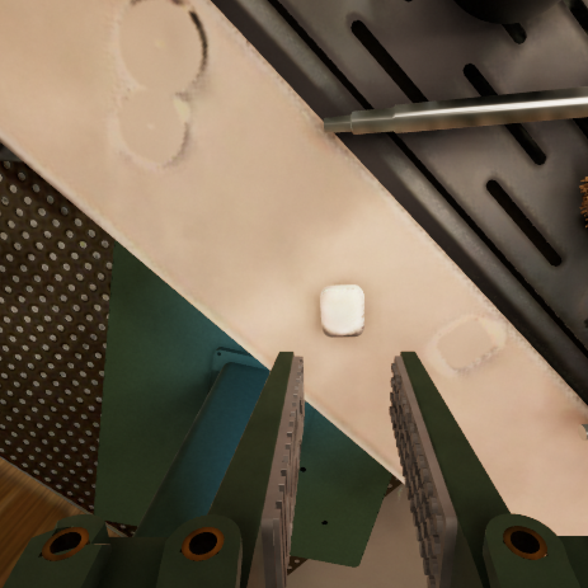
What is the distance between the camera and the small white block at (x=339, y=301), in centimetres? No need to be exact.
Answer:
17 cm
